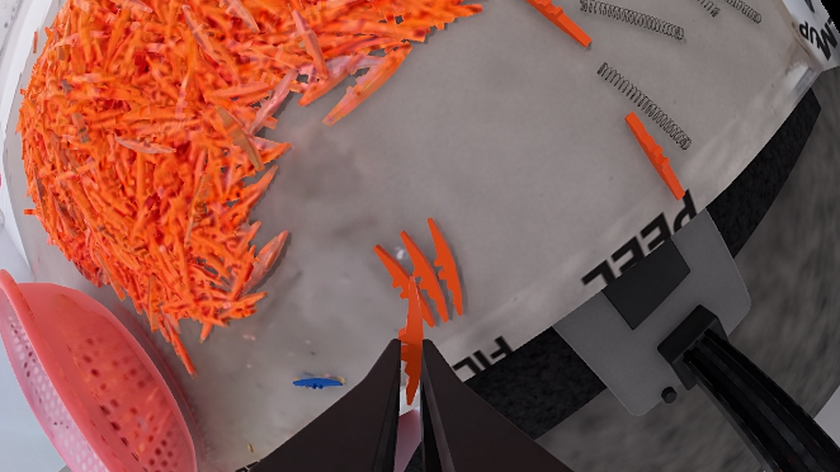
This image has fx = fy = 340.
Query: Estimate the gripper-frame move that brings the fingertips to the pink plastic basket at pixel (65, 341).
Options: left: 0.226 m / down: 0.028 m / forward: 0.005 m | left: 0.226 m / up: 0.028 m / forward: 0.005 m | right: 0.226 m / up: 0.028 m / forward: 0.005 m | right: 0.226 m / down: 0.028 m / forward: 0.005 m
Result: left: 0.226 m / down: 0.028 m / forward: 0.005 m
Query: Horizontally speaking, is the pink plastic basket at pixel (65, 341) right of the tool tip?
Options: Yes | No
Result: No
